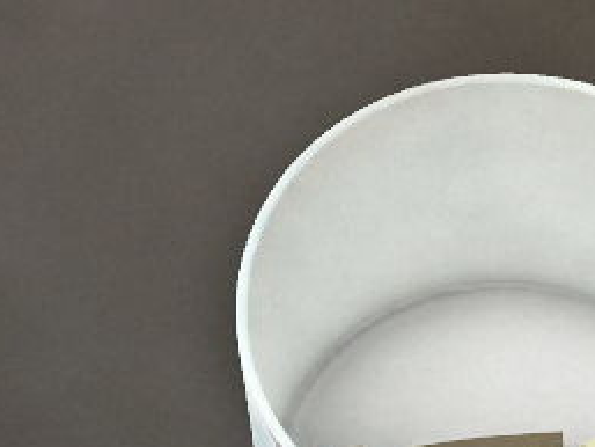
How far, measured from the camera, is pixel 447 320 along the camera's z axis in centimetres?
38.8

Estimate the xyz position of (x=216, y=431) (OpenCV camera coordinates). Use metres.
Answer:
(-0.008, 0.022, 0.384)

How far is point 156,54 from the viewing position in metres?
0.408

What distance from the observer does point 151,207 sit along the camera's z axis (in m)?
0.398

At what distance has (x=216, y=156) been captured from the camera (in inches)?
15.80

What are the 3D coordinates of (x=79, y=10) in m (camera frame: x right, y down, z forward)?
(-0.024, -0.024, 0.412)

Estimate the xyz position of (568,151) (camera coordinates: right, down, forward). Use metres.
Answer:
(0.027, -0.007, 0.365)

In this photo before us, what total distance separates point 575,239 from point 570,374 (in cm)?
1.5

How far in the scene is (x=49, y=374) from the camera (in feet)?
1.274

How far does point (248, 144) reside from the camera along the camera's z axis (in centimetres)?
40.2

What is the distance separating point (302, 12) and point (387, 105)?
5.8cm

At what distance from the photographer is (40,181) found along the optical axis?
0.401 m

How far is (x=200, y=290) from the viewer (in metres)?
0.393

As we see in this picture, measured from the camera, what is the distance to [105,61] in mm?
408
